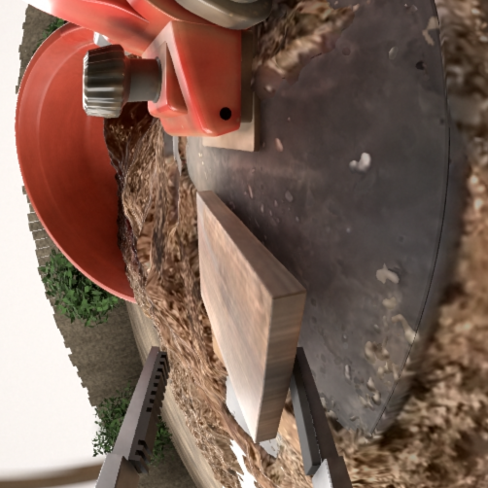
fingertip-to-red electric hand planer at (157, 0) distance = 17 centimetres
